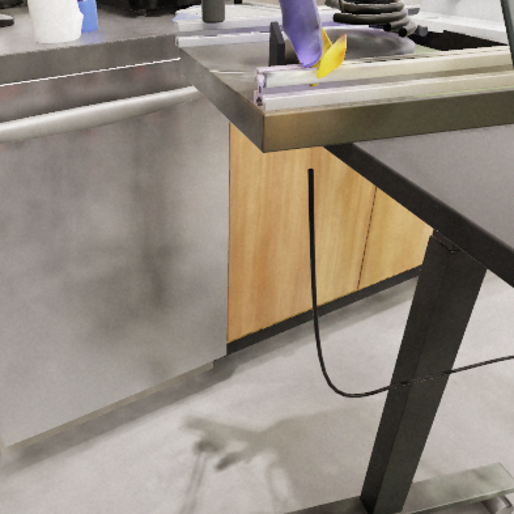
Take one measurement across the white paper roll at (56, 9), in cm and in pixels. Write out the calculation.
Physical span ~ 7.9 cm
Endpoints: (30, 14), (78, 6)
Span in pixels = sqrt((78 - 30)**2 + (14 - 6)**2) = 49 px
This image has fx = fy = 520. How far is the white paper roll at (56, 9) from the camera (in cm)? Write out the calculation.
Distance from the camera = focal length * physical span / span in pixels = 520 * 7.9 / 49 = 83.8 cm
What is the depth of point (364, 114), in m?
0.39
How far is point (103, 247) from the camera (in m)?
0.99
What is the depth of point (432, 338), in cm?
74.2
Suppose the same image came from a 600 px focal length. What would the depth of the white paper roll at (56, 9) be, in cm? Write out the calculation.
Distance from the camera = focal length * physical span / span in pixels = 600 * 7.9 / 49 = 96.7 cm
